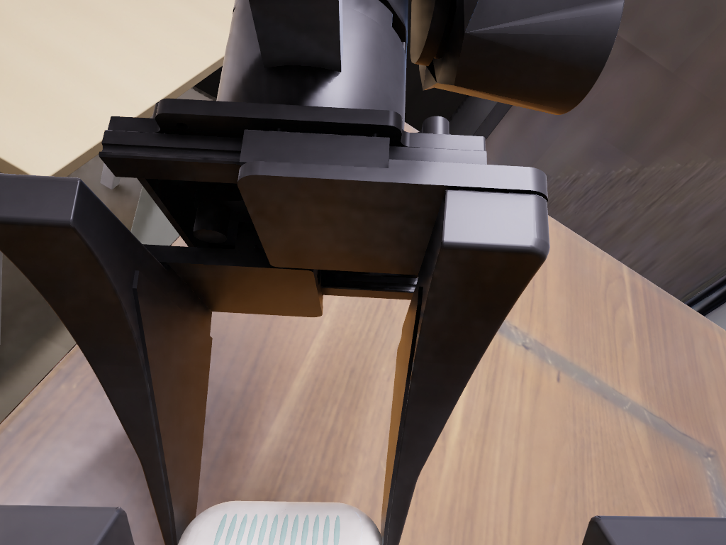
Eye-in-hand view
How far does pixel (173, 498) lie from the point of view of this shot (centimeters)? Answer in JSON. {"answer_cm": 15.3}
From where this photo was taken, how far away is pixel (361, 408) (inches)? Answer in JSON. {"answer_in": 13.1}
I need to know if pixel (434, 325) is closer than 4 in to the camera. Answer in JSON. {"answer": false}
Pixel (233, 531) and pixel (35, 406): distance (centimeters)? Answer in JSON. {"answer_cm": 14.9}
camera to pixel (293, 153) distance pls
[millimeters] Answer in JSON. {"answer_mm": 106}
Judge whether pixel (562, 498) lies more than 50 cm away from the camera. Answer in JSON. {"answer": false}
